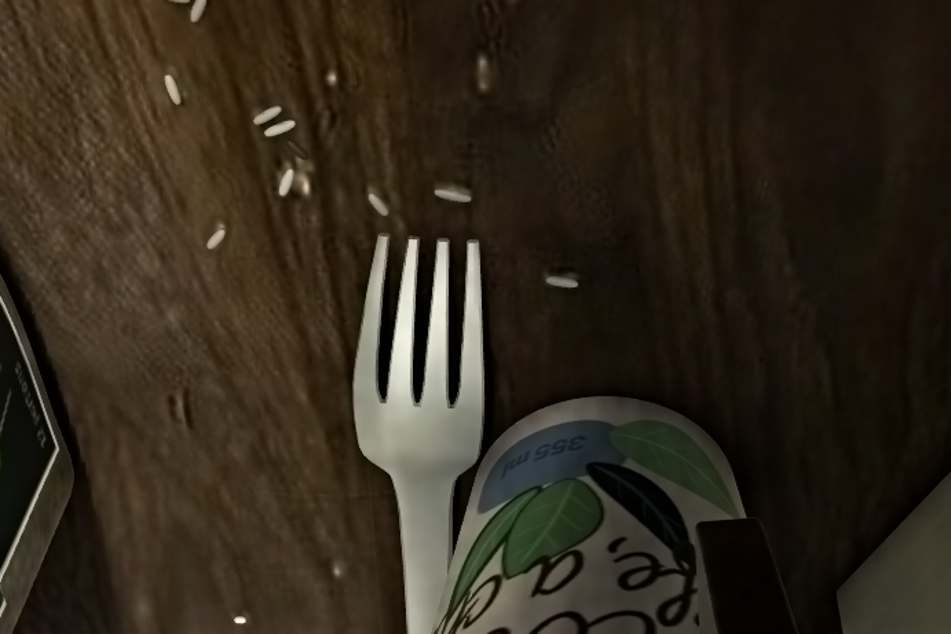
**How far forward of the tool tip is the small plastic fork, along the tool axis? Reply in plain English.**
The small plastic fork lies ahead of the gripper tips, along the gripper axis, by 143mm.

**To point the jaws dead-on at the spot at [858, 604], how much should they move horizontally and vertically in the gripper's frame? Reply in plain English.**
The sideways and vertical offset from the gripper's axis to the spot at [858, 604] is 31mm right and 75mm down.

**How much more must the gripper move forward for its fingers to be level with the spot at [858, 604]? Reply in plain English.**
Projected onto the approach axis, the distance from the fingertips to the spot at [858, 604] comes to 160mm.

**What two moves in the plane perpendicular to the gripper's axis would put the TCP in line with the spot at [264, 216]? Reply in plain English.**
The alignment correction needed for the spot at [264, 216] in gripper coordinates is 93mm left and 18mm up.

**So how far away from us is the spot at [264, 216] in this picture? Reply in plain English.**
The spot at [264, 216] is at a depth of 296mm.

